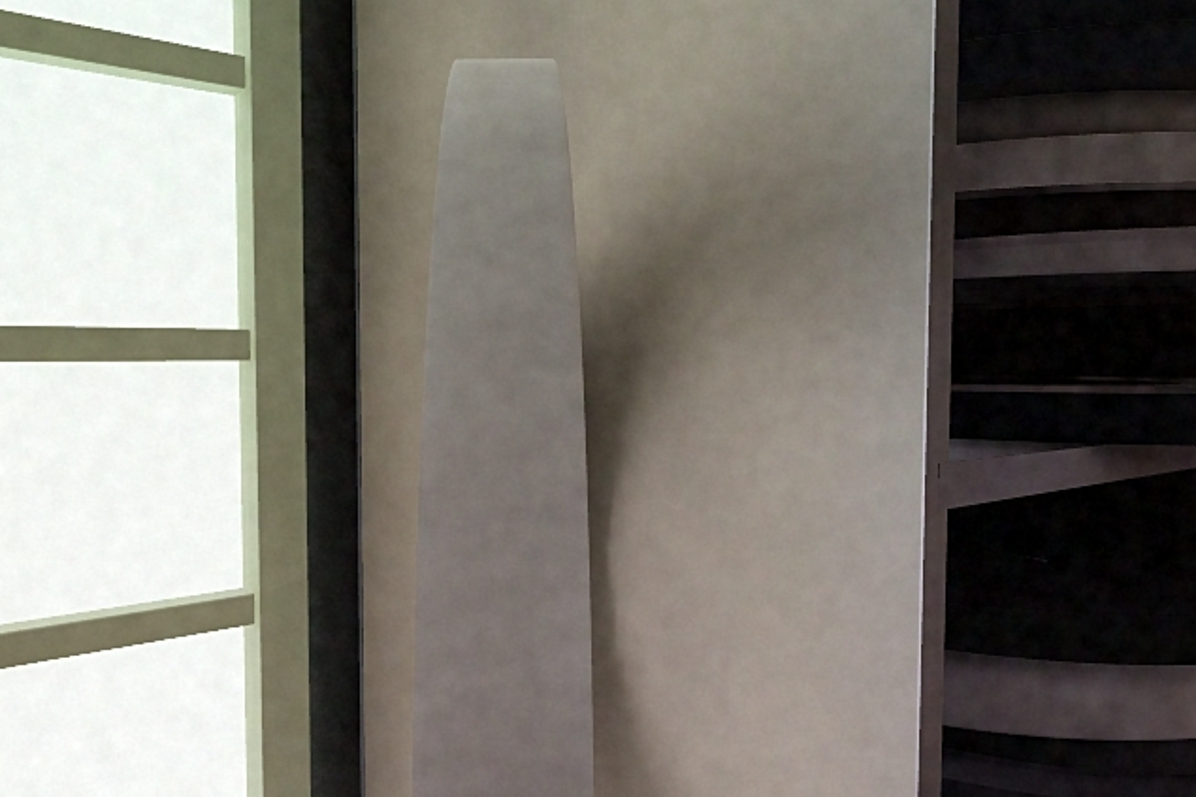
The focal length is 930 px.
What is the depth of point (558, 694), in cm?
14.5
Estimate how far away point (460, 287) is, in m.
0.172
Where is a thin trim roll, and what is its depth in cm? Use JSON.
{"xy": [1014, 162], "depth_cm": 45.2}
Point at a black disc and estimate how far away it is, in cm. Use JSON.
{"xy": [1147, 409], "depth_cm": 41.1}
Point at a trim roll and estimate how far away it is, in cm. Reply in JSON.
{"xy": [486, 560], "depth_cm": 15.0}
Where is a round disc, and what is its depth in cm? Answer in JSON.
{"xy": [1189, 266], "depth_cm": 43.0}
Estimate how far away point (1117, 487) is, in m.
0.732
